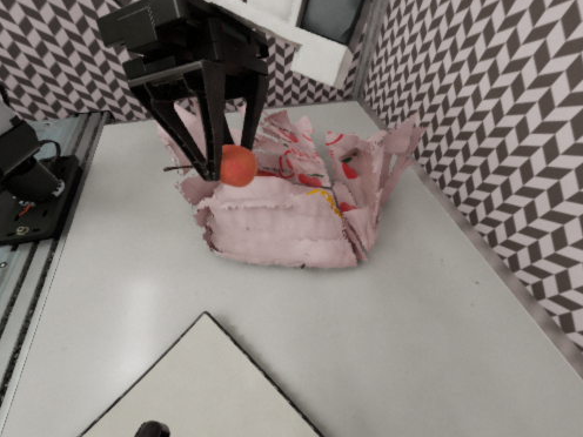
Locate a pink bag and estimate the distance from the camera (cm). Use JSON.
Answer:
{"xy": [267, 210], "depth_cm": 33.7}

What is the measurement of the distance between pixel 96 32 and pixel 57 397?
675 millimetres

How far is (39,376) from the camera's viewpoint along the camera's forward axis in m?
0.290

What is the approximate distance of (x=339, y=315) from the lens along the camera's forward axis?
348mm

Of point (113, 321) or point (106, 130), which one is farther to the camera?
point (106, 130)

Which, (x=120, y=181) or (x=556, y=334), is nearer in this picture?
(x=556, y=334)

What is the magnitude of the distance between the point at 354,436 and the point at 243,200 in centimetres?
31.3

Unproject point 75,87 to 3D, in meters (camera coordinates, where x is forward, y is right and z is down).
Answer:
(0.583, -0.527, -0.320)

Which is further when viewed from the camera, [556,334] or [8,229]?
[8,229]

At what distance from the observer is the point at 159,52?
0.141 metres

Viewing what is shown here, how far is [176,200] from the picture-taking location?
1.528 ft

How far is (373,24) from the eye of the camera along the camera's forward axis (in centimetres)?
61.0

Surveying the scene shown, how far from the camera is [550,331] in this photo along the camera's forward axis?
0.355m

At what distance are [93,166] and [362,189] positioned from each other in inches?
22.52

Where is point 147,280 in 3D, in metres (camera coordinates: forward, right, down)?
(0.368, -0.224, 0.097)

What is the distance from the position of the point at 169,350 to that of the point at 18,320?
0.759 feet

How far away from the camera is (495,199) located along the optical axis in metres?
0.420

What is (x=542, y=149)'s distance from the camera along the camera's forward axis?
34.6 cm

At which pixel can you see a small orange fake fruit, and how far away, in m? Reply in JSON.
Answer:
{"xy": [239, 159], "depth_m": 0.181}
